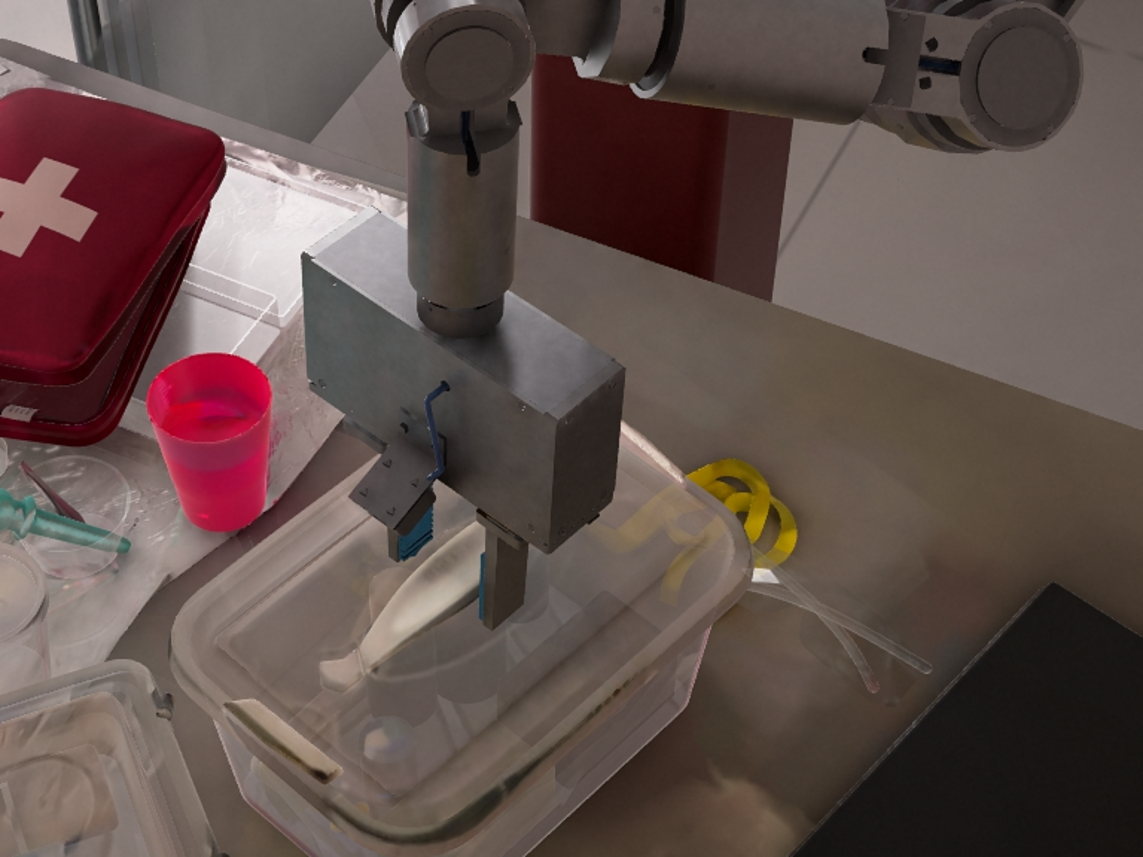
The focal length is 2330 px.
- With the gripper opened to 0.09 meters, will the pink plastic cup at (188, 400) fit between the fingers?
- yes
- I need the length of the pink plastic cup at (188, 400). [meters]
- 0.10 meters
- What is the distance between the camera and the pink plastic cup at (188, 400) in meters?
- 1.26 meters
